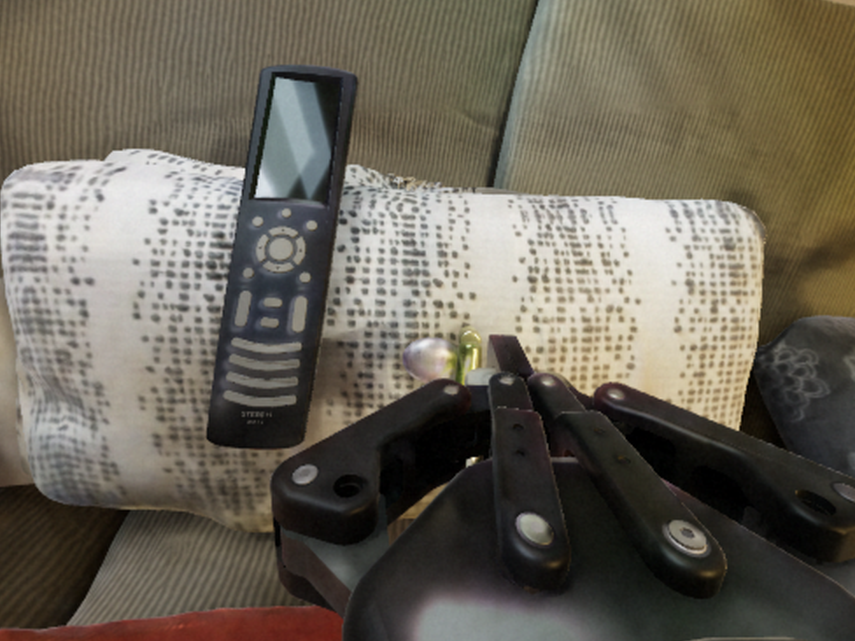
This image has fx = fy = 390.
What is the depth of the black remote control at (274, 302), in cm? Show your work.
Actual size ≈ 23.1 cm
Endpoints: (254, 449), (309, 64)
Apparent size = √((309 − 254)² + (449 − 64)²) = 389 px
Depth = focal length × actual size / apparent size = 390 × 23.1 / 389 = 23.2 cm
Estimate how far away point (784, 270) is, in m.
0.450
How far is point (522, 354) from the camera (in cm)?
14.3
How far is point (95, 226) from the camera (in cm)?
24.3
